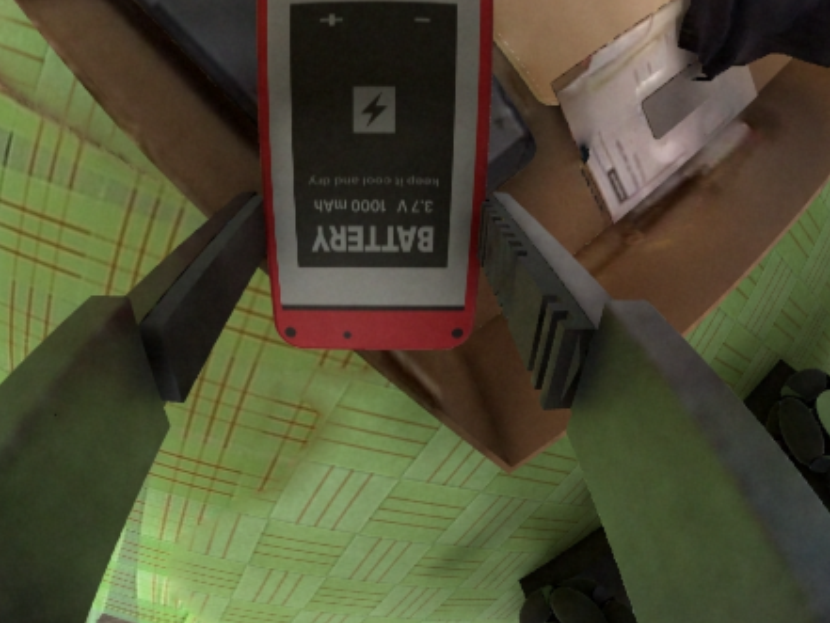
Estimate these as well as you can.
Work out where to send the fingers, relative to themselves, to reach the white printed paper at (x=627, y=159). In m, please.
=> right: 0.111; up: 0.001; forward: 0.089
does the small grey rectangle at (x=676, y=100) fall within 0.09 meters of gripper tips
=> No.
